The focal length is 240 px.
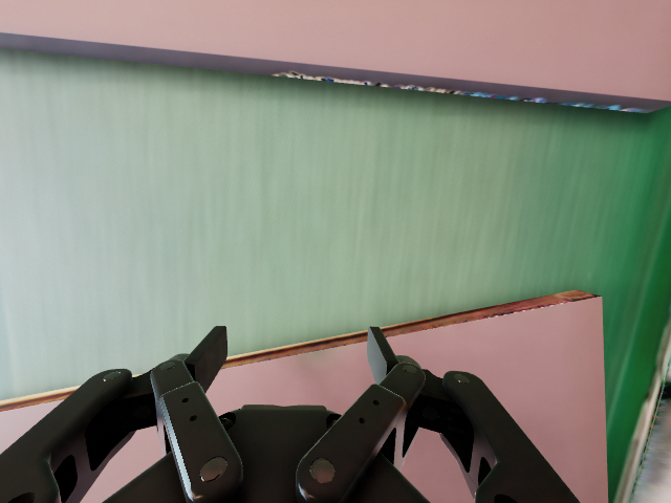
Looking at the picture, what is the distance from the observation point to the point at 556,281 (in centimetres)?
23.9

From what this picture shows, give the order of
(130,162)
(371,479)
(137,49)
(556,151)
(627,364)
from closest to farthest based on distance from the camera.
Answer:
(371,479), (137,49), (130,162), (556,151), (627,364)

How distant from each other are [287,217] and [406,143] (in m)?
0.118

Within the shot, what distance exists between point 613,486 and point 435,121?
0.420m

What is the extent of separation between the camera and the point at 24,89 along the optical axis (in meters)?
0.166

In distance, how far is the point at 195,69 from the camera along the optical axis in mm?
180

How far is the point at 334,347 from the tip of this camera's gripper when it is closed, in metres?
0.059

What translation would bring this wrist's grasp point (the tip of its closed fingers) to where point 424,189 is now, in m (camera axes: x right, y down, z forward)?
(0.100, -0.107, 0.057)

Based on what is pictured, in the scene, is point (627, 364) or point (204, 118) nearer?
point (204, 118)

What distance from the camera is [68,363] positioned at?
19.8 cm

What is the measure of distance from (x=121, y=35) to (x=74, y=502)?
0.256 m

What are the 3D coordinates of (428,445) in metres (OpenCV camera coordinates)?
(0.080, 0.176, 0.225)

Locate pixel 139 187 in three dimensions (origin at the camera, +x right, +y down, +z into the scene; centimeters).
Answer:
(-16.8, -5.5, 18.6)

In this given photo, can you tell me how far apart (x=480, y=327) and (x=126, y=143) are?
0.334 m

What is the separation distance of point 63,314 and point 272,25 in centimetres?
29.7

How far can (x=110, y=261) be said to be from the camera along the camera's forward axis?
19.1 centimetres

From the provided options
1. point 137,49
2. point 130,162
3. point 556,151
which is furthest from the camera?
point 556,151

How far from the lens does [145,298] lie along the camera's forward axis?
0.652 ft

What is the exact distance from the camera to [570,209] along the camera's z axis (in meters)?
0.231

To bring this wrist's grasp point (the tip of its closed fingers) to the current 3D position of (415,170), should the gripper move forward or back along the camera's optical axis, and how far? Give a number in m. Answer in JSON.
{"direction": "forward", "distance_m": 0.054}

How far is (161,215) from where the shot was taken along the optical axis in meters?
0.191

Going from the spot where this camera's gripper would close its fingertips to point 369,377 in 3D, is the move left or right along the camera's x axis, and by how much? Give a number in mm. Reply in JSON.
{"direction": "right", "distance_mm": 53}

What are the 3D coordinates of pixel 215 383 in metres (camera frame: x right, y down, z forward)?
(-0.106, 0.113, 0.195)

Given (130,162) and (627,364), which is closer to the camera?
(130,162)

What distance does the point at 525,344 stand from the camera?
220 mm

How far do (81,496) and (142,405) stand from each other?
0.083 ft

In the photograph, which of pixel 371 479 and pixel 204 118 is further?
pixel 204 118
